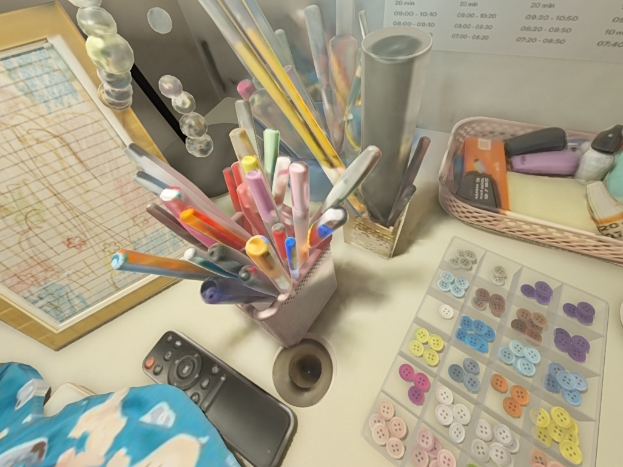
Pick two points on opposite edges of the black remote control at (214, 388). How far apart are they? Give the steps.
Real size ≈ 13.9 cm
Opposite edges: (158, 340), (284, 448)
Apparent size = √((284 - 158)² + (448 - 340)²) = 166 px
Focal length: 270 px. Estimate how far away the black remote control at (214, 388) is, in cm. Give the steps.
Distance from the camera = focal length × real size / apparent size = 270 × 13.9 / 166 = 22.6 cm
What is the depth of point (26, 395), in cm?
22.3
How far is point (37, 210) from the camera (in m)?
0.210
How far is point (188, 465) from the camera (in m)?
0.175
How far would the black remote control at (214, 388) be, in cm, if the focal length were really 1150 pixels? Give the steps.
Distance from the camera = focal length × real size / apparent size = 1150 × 13.9 / 166 = 96.3 cm
